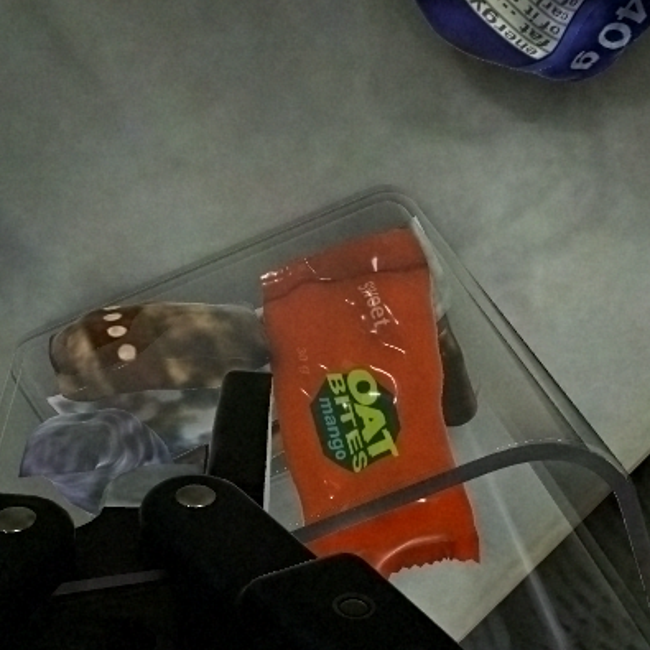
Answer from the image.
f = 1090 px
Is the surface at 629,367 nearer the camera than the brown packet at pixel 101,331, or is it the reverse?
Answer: brown packet at pixel 101,331
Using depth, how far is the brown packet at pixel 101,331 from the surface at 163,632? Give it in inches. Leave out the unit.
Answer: 8.4
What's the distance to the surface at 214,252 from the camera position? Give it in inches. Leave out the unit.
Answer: 13.5
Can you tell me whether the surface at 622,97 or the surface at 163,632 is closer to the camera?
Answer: surface at 163,632
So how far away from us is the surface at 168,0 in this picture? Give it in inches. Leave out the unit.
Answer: 12.0
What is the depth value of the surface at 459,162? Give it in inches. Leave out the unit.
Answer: 13.4
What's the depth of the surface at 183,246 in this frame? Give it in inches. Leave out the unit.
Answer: 13.4
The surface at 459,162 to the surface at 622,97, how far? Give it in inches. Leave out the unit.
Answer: 2.1
